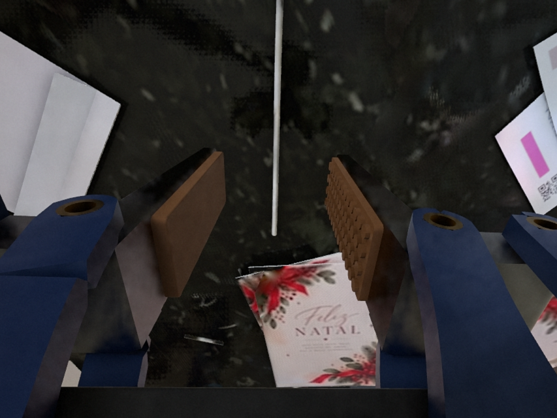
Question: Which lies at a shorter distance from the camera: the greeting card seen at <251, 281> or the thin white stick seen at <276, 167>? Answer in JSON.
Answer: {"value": "thin white stick"}

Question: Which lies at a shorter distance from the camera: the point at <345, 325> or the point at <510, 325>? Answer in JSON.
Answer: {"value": "point at <510, 325>"}

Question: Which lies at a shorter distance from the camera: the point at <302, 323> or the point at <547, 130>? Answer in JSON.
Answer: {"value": "point at <547, 130>"}

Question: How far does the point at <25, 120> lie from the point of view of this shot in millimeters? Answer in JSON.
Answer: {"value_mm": 160}

